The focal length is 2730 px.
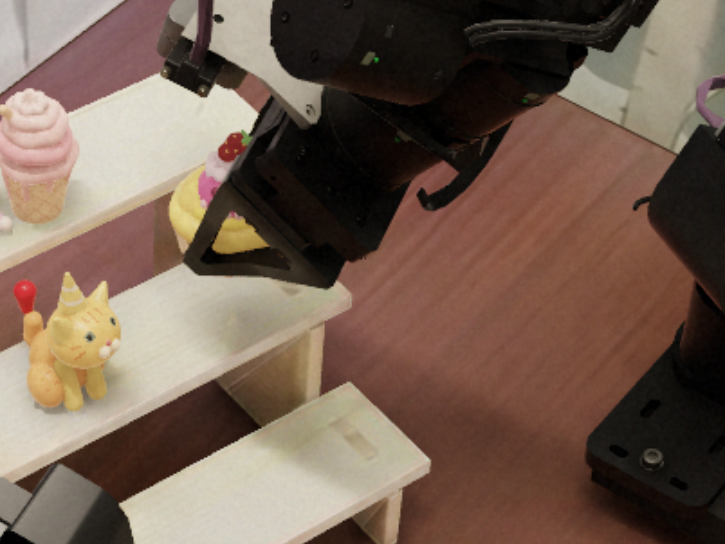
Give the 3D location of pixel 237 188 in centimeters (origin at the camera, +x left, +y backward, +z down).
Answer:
(5.4, -117.7, -3.6)

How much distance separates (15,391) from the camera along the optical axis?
1278 mm

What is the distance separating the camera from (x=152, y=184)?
1.297 m

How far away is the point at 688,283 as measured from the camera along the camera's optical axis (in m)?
1.513

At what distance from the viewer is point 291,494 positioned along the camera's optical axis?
132.1 cm

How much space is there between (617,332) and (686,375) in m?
0.102

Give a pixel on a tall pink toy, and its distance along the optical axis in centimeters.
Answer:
(20, 146), 123.6 centimeters

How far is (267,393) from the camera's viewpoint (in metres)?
1.396

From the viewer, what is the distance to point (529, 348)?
147.0cm

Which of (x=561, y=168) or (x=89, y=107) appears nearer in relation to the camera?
(x=89, y=107)

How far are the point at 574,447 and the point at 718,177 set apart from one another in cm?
19.3

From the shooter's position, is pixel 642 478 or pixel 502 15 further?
pixel 642 478

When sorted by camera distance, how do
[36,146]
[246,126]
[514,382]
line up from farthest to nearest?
[514,382], [246,126], [36,146]

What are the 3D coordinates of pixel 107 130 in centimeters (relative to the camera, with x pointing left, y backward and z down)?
(12.3, -132.2, -6.8)

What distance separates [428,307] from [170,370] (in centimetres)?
23.4

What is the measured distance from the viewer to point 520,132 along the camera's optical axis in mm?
1595

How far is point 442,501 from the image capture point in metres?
1.389

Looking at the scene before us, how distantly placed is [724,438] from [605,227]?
0.207m
